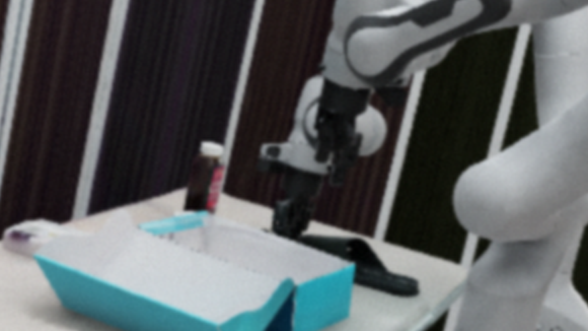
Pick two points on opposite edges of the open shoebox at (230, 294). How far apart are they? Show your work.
Physical size ≈ 43.6 cm
Edge pixels: (64, 234), (324, 328)
Size in pixels = √((324 − 64)² + (328 − 234)²) = 276 px
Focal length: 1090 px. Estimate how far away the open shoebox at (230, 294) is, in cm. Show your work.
Depth = focal length × physical size ÷ size in pixels = 1090 × 43.6 ÷ 276 = 172.2 cm
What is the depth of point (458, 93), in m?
3.662
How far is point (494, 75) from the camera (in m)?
3.623
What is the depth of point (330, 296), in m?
1.812
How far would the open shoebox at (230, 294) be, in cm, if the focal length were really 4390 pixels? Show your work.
Depth = focal length × physical size ÷ size in pixels = 4390 × 43.6 ÷ 276 = 693.5 cm
